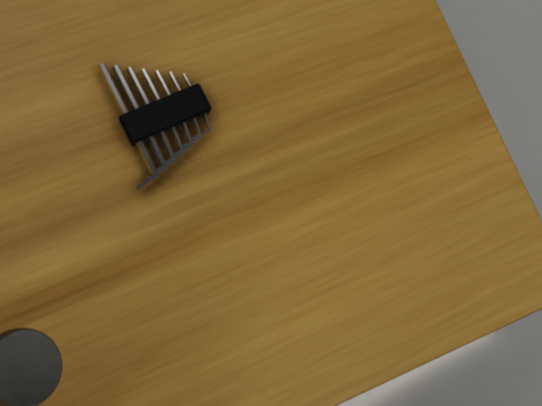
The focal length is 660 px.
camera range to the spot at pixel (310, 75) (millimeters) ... 510
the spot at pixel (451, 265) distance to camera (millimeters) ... 500
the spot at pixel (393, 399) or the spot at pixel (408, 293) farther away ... spot at pixel (393, 399)
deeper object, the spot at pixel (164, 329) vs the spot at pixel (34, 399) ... spot at pixel (34, 399)
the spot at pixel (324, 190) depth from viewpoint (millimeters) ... 493
